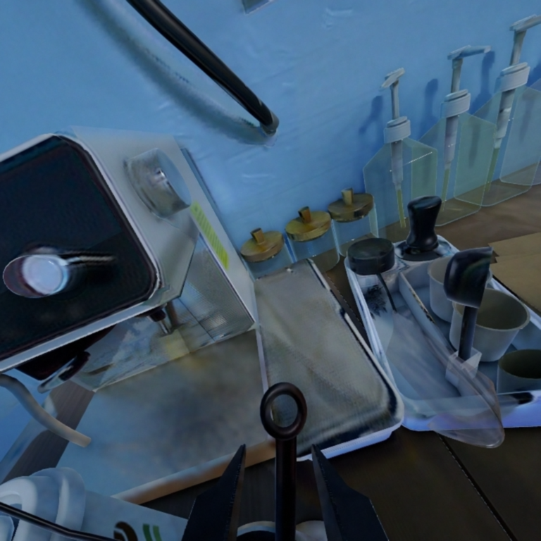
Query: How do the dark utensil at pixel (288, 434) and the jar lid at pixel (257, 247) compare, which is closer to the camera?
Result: dark utensil
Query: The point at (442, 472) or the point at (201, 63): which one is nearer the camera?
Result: point at (442, 472)
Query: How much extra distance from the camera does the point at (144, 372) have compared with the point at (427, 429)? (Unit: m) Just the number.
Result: 0.134
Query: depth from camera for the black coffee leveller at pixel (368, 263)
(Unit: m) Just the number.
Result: 0.310
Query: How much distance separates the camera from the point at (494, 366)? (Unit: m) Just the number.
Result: 0.222
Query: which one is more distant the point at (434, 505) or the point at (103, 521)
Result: point at (434, 505)
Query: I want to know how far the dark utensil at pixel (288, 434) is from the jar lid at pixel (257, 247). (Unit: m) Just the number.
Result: 0.346
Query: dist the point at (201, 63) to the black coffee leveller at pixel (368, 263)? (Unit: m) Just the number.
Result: 0.329
